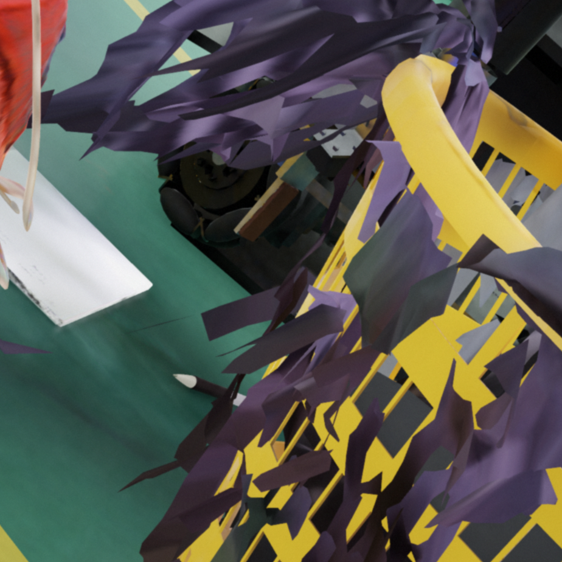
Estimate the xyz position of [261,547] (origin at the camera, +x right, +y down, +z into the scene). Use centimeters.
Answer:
(-0.9, 12.9, 103.7)

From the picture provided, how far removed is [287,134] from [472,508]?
11.42 inches

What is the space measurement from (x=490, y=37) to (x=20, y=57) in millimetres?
236

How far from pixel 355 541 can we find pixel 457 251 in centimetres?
24.8

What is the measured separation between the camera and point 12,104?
31.97 inches

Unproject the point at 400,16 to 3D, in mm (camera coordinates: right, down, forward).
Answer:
(55, -122, 992)

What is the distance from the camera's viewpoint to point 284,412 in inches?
36.76

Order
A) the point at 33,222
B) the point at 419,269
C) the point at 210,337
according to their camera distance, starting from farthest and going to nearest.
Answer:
the point at 33,222, the point at 210,337, the point at 419,269

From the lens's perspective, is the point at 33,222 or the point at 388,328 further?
the point at 33,222

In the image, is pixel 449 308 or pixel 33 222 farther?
pixel 33 222

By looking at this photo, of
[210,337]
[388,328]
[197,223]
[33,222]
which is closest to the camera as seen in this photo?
[388,328]

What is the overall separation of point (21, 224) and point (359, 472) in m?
0.554

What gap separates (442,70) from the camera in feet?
3.470

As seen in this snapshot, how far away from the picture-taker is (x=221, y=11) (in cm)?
95.1

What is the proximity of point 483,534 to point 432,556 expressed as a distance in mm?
84

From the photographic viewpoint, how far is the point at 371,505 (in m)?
0.899

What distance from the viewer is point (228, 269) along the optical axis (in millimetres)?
1677

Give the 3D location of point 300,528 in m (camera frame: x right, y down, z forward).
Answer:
(0.008, 0.105, 0.910)

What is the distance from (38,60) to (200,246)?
875mm

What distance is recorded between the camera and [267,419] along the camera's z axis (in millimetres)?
935

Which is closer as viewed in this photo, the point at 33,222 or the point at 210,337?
the point at 210,337

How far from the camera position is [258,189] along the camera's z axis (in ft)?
5.341

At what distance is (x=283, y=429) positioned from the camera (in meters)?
1.052
